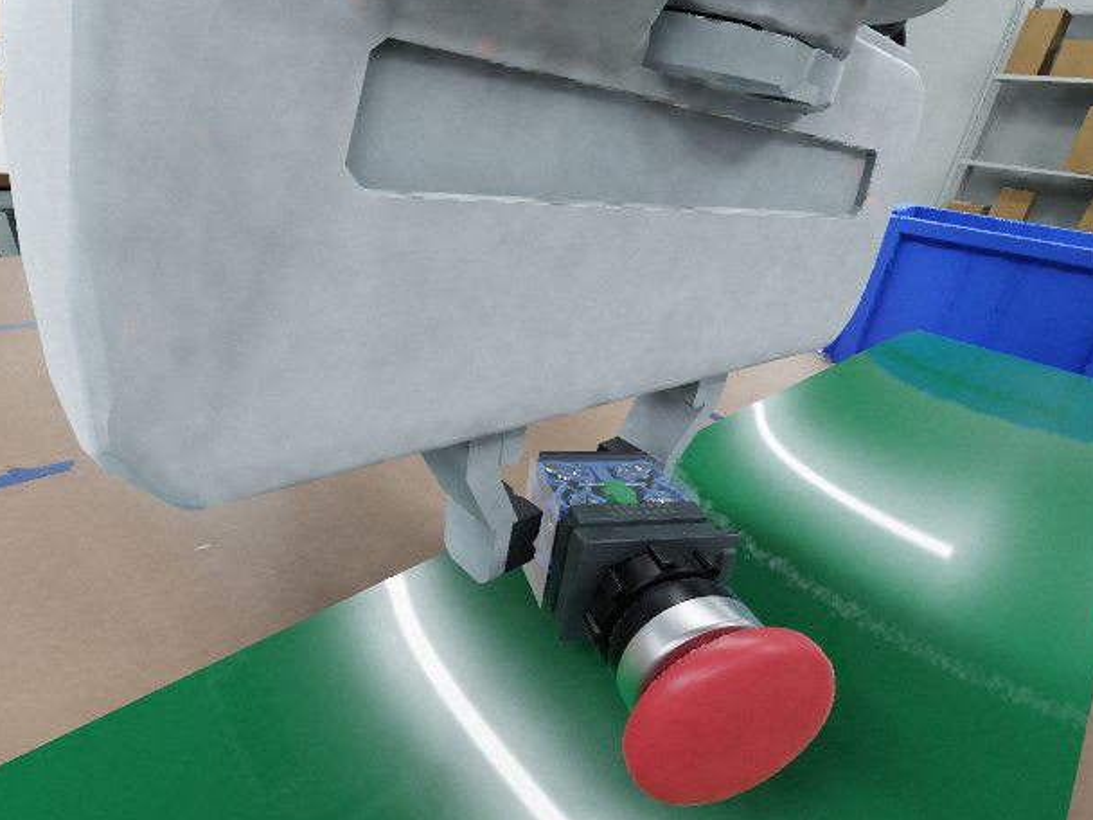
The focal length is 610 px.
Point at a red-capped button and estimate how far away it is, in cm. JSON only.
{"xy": [658, 587], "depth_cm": 11.8}
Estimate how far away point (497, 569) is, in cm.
13.9
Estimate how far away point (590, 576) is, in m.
0.128
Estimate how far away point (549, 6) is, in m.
0.069
